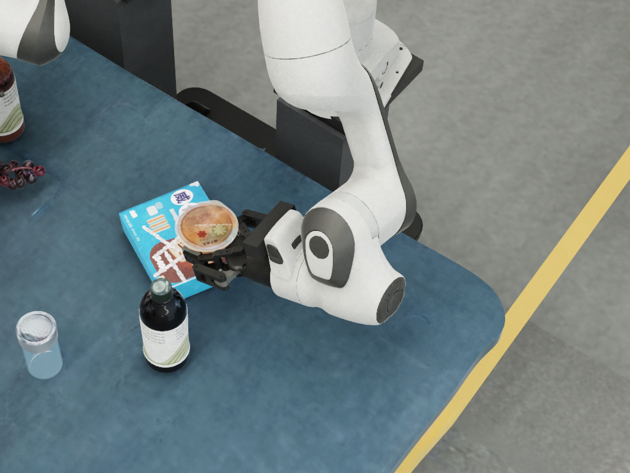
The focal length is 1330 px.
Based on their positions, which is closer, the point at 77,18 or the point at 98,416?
the point at 98,416

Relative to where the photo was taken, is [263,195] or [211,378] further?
[263,195]

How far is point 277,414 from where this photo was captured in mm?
1922

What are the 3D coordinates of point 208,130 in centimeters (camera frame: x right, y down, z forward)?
(-17.8, -17.7, 222.1)

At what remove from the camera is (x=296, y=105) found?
65.41 inches

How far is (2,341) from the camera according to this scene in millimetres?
1971

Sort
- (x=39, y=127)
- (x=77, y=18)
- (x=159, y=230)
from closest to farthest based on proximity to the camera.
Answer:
(x=159, y=230) < (x=39, y=127) < (x=77, y=18)

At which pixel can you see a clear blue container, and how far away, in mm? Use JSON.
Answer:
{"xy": [52, 359], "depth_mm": 1904}

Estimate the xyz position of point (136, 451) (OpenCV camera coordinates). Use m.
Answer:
(-0.252, 0.303, 1.879)

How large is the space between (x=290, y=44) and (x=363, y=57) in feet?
1.826

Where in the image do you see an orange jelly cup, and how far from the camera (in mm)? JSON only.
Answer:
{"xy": [201, 233], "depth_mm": 1913}

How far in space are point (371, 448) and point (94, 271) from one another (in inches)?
20.02

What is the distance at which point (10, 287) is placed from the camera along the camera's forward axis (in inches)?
79.74

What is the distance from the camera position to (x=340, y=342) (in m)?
1.996

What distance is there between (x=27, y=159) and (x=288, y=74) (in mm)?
698

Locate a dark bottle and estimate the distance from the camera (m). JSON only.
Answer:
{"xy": [164, 320], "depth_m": 1.838}

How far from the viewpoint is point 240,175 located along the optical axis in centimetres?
217.0

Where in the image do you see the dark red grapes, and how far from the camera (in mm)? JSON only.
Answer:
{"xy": [11, 185], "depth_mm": 2071}

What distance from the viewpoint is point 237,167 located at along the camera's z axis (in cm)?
217.9

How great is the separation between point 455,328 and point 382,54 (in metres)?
0.487

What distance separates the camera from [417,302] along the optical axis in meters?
2.043
